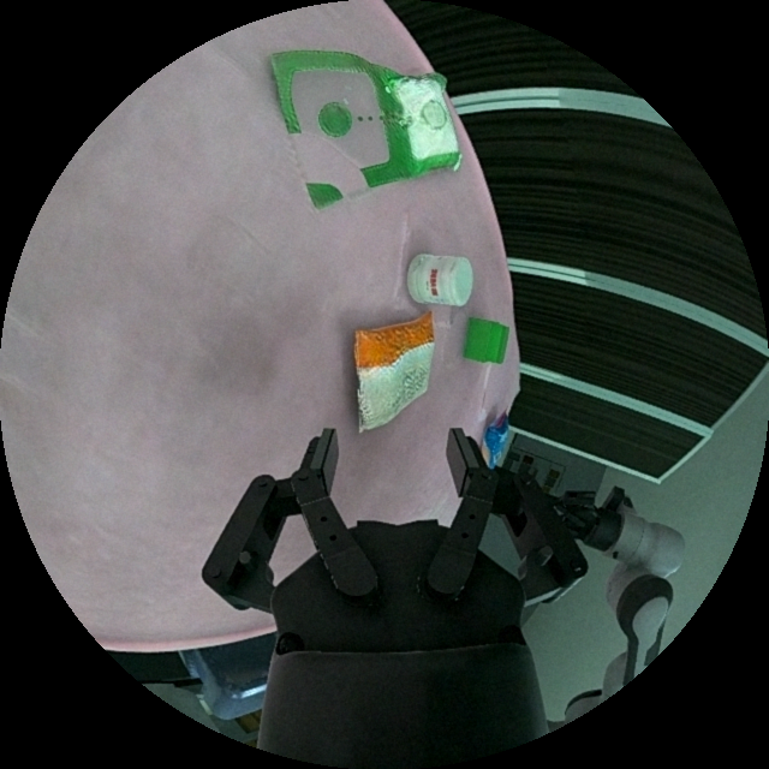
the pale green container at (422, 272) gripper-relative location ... 3 cm to the right; 9 cm up; 14 cm forward
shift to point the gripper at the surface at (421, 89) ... 3 cm to the right; 30 cm up
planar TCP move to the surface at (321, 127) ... 5 cm to the left; 21 cm up
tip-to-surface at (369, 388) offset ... 2 cm to the left; 0 cm up; 7 cm forward
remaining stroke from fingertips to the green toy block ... 25 cm
